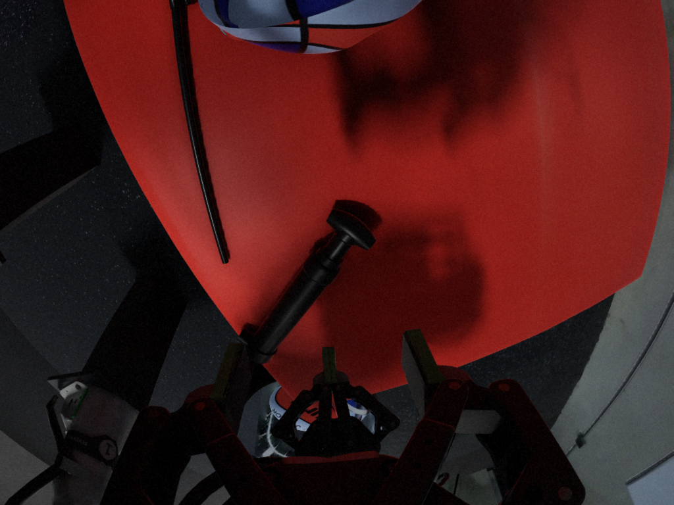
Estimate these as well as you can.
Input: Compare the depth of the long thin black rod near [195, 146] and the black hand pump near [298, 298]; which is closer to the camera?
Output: It's the long thin black rod.
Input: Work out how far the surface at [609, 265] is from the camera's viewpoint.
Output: Its depth is about 37.3 cm.
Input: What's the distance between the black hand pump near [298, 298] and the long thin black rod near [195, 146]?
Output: I'd say 17.6 cm.
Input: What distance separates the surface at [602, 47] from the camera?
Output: About 19.9 cm from the camera.
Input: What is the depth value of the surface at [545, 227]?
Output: Roughly 32.3 cm from the viewpoint.
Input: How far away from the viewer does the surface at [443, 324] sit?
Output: 39.2 cm, roughly.
